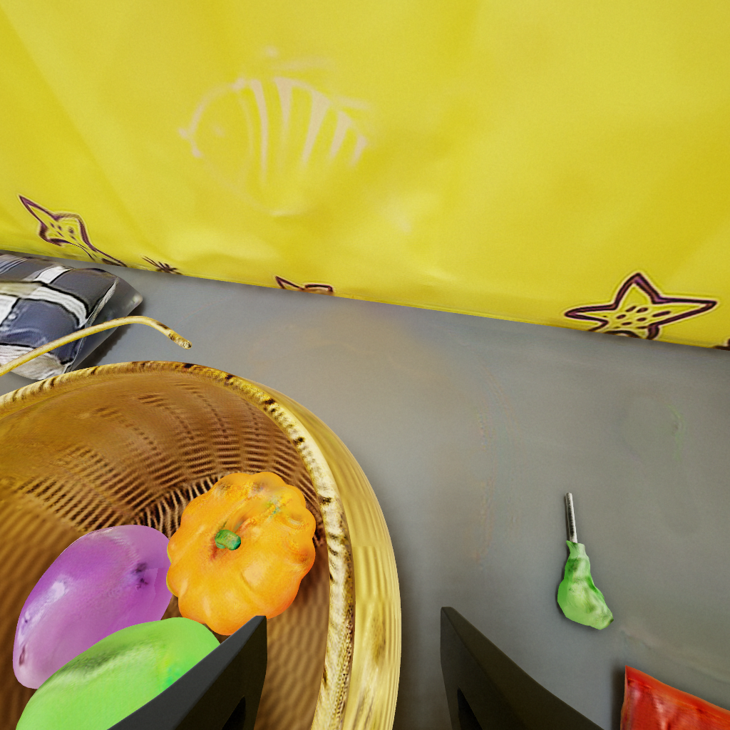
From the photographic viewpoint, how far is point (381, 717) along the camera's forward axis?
0.338 feet

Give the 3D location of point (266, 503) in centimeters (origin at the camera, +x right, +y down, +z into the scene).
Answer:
(-5.6, 7.9, 18.5)

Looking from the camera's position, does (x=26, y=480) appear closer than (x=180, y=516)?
Yes

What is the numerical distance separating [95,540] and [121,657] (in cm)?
7.6

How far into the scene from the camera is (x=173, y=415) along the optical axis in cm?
22.9

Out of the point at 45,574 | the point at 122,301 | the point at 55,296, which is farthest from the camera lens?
the point at 122,301

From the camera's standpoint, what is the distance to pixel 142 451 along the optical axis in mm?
234

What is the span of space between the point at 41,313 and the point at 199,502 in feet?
0.931

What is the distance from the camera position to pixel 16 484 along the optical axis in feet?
0.619

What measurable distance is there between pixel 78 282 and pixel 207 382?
30.5 centimetres

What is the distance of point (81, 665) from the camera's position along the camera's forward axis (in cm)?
12.9

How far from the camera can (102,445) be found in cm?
21.7

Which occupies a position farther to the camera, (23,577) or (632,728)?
(23,577)

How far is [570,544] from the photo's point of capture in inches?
8.52

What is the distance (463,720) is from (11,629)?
0.876ft

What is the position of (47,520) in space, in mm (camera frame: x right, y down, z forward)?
(-203, 99, 207)

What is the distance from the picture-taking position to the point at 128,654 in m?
0.134

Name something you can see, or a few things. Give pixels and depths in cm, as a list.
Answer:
- orange pumpkin (260, 569): 16.7 cm
- green toy (572, 597): 19.2 cm
